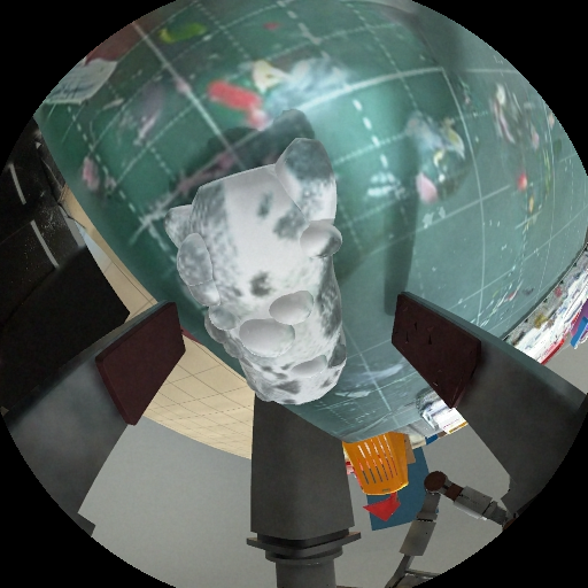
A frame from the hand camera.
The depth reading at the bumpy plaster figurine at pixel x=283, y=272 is 43 mm.
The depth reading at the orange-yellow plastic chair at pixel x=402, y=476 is 702 mm.
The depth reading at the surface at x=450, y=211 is 61 mm.
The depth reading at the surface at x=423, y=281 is 79 mm.
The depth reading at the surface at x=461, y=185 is 55 mm.
